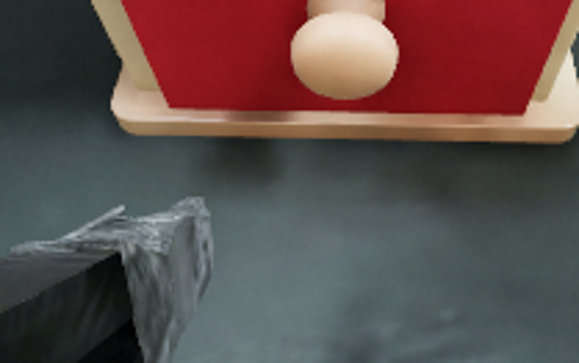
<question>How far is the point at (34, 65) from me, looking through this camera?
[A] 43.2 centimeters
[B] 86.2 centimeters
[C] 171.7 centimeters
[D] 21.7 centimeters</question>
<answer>D</answer>
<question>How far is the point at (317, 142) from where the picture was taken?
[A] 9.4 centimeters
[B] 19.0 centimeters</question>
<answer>B</answer>
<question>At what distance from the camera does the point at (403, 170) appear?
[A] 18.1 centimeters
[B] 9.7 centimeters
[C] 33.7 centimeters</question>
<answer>A</answer>
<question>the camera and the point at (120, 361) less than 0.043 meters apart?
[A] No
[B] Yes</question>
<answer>A</answer>
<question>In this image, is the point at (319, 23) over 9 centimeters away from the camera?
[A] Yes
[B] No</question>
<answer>A</answer>
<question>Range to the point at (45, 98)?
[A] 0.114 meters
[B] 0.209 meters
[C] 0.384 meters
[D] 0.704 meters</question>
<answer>B</answer>
